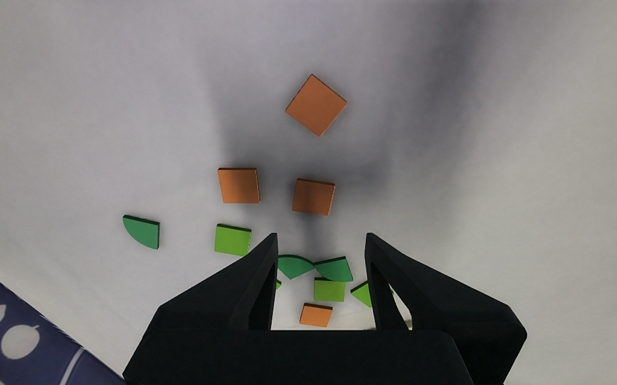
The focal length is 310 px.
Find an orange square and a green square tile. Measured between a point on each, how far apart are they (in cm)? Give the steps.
Orange square: pixel (314, 203), depth ~ 21.2 cm
Green square tile: pixel (233, 236), depth ~ 23.1 cm
Difference across the image ~ 6.5 cm
Depth difference = 23.1 - 21.2 = 1.9 cm
Straight-line distance = sqrt(difference across the image**2 + depth difference**2) = sqrt(6.5**2 + 1.9**2) = 6.8 cm
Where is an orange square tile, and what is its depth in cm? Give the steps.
Location: (322, 317)
Edges: (301, 313), (330, 317)
Span in pixels = sqrt((330 - 301)**2 + (317 - 313)**2) = 29 px
Physical span ~ 2.6 cm
Distance = focal length * physical span / span in pixels = 310 * 2.6 / 29 = 27.8 cm
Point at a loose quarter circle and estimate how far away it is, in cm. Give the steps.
Location: (337, 269)
Edges: (321, 274), (349, 268)
Span in pixels = sqrt((349 - 321)**2 + (274 - 268)**2) = 29 px
Physical span ~ 2.3 cm
Distance = focal length * physical span / span in pixels = 310 * 2.3 / 29 = 24.6 cm
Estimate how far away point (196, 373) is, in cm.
6.3
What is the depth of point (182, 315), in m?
0.072
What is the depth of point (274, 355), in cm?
6.5
